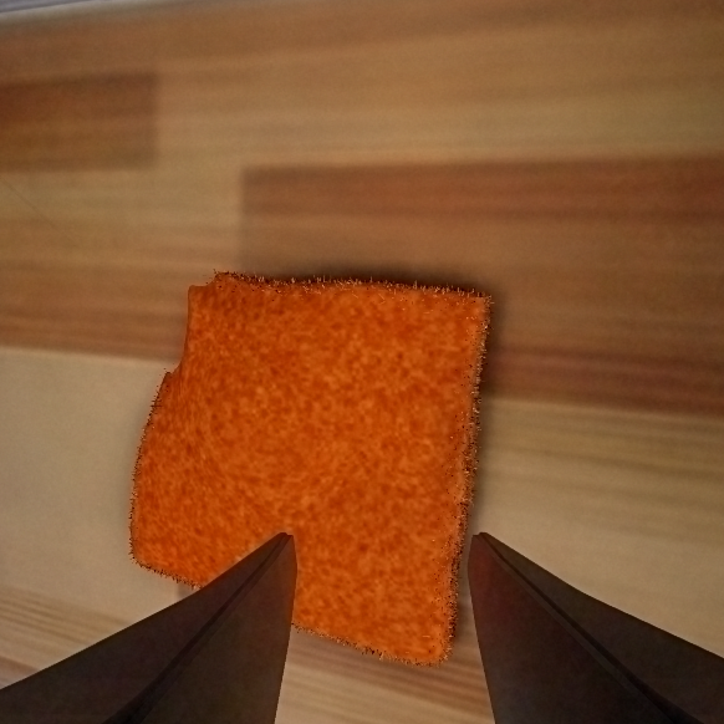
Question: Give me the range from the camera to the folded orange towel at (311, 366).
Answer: 0.154 m

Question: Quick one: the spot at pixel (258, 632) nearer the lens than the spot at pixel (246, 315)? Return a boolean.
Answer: true

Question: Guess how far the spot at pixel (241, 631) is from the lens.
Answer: 0.070 m

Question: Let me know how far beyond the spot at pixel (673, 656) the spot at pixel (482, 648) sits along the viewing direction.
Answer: 0.047 m

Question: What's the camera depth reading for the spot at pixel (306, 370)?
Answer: 0.155 m

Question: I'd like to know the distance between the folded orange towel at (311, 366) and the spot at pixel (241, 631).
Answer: 0.090 m

